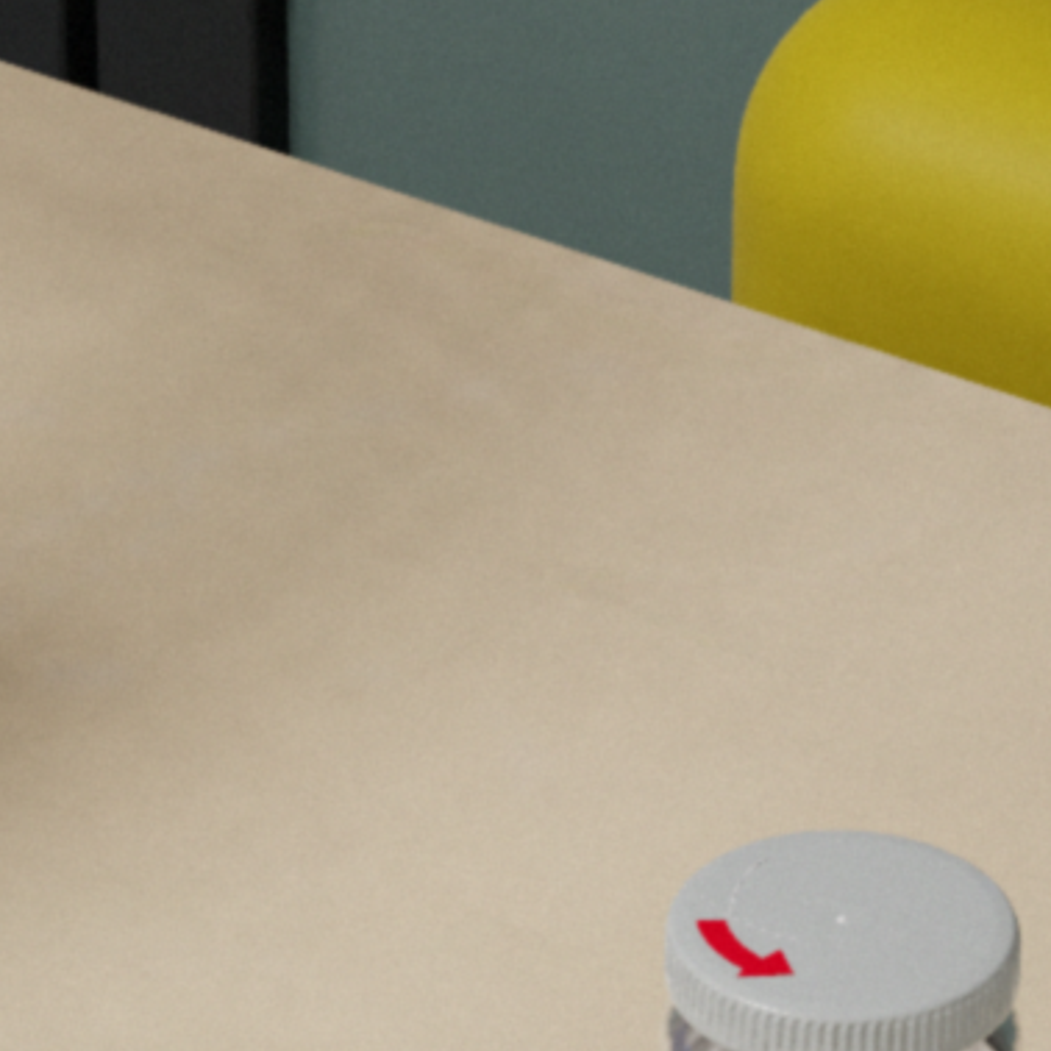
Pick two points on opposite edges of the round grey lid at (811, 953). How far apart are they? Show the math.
Physical size ≈ 5.1 cm
Opposite edges: (665, 953), (1020, 953)
Size in the image = 1020 − 665 = 355 px
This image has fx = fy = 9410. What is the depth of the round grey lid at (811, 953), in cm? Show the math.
Distance from the camera = focal length × physical size / size in the image = 9410 × 5.1 / 355 = 135.2 cm
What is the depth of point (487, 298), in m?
1.75
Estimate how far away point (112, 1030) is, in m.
1.54
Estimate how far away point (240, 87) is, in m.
2.41
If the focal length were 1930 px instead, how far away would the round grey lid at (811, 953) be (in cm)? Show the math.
Distance from the camera = focal length × physical size / size in the image = 1930 × 5.1 / 355 = 27.7 cm
